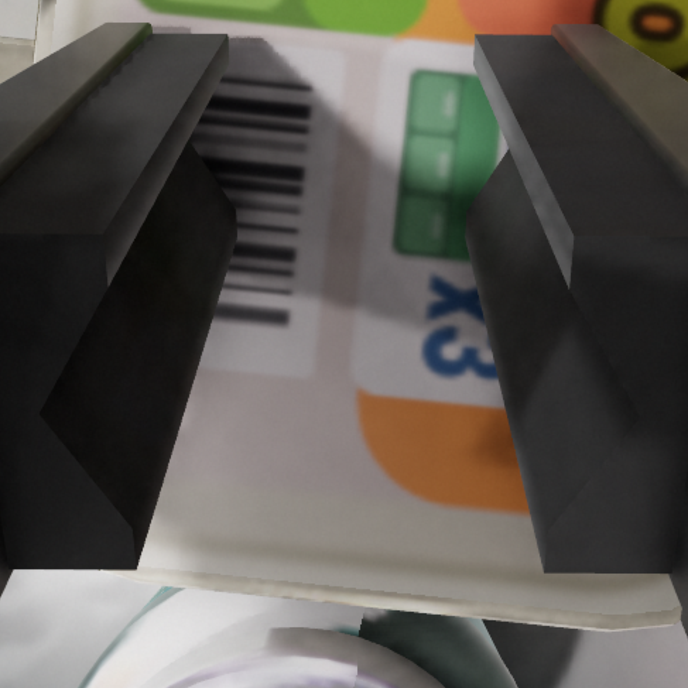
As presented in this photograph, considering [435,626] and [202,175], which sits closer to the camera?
[202,175]

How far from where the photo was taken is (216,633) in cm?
13.1

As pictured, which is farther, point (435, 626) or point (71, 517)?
point (435, 626)

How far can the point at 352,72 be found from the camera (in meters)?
0.115

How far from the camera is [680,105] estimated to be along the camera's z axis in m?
0.075

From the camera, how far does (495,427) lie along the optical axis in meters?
0.116

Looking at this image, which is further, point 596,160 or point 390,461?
point 390,461

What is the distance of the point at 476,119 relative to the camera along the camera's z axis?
11.5 cm

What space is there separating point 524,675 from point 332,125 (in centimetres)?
13.0

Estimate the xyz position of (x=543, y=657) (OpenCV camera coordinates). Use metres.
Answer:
(0.037, 0.059, 0.206)

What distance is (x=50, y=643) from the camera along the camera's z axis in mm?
208

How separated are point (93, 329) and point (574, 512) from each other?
3.2 cm

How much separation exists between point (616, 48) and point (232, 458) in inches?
2.22

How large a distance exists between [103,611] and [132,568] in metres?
0.151

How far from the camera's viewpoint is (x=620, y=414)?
0.062m

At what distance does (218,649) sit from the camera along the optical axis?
126 mm

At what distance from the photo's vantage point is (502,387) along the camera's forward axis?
0.083 metres

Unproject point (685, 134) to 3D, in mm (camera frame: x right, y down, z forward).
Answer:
(22, -13, 69)

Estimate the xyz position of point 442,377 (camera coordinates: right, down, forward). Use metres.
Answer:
(0.010, 0.004, 0.115)

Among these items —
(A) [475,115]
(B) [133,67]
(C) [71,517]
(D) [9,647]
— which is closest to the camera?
(C) [71,517]

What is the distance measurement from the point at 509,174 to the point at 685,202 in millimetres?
46

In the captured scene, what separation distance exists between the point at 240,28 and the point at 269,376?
3.7 centimetres

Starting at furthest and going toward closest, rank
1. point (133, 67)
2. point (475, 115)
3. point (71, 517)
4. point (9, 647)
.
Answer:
point (9, 647) → point (475, 115) → point (133, 67) → point (71, 517)
